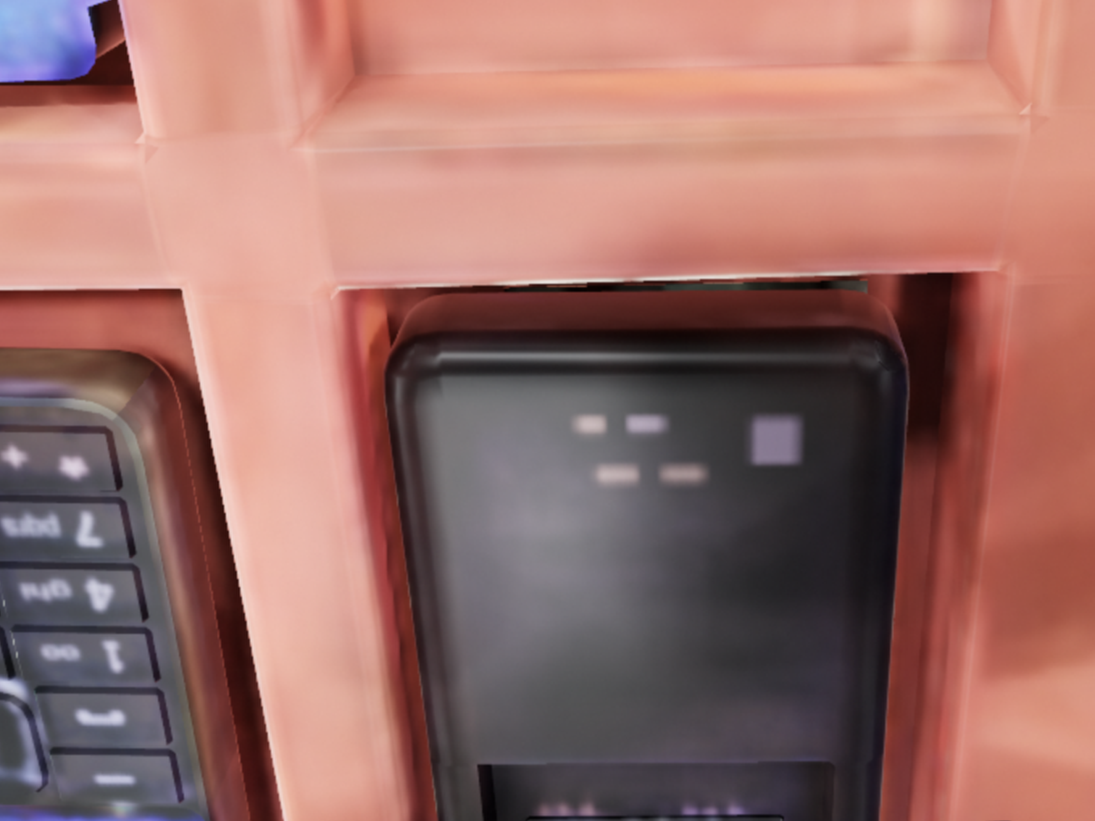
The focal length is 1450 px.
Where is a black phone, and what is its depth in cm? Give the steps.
Location: (576, 507)
Edges: (422, 695), (888, 695)
Span in the image = 888 - 422 = 466 px
True span: about 4.6 cm
Depth = focal length * true span / span in the image = 1450 * 4.6 / 466 = 14.3 cm
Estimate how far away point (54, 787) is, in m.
0.15
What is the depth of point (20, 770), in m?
0.14
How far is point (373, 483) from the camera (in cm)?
13.5
